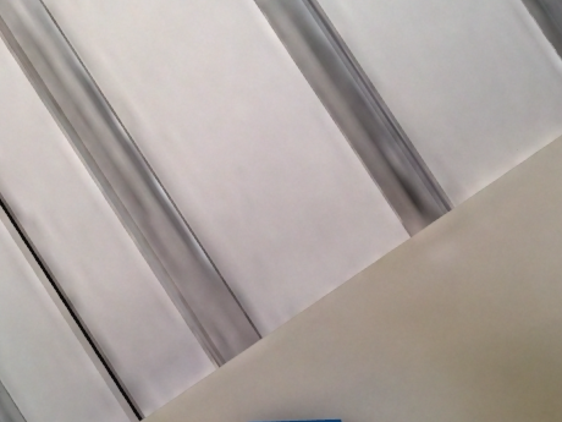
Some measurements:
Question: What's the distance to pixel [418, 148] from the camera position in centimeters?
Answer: 10.4 centimeters

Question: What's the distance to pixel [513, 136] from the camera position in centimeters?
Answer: 10.4 centimeters

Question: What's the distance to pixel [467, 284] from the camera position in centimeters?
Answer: 10.3 centimeters

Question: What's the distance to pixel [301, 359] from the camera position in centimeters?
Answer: 10.3 centimeters

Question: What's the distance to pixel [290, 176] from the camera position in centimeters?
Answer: 10.5 centimeters

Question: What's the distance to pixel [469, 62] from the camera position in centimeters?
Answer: 10.5 centimeters

